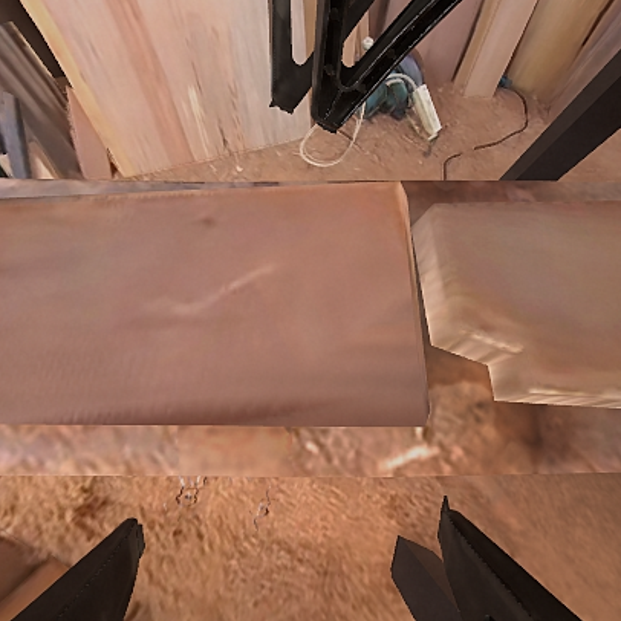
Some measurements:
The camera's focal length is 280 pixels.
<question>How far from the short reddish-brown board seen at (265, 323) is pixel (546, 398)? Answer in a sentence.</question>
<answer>That's roughly 0.148 m.</answer>
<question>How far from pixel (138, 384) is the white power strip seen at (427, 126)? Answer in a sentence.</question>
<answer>That's roughly 1.138 m.</answer>
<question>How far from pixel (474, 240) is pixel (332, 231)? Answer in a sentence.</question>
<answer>That's roughly 0.083 m.</answer>
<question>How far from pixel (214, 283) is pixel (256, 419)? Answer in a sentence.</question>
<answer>That's roughly 0.072 m.</answer>
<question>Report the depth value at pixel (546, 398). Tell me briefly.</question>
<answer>Roughly 0.153 m.</answer>
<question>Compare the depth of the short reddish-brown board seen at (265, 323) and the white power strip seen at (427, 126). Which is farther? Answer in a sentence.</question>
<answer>The white power strip sits farther back.</answer>
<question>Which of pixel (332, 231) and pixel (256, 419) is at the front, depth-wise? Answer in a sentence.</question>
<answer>Pixel (256, 419) sits closer.</answer>
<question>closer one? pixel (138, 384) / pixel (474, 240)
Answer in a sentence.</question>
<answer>That would be pixel (138, 384).</answer>
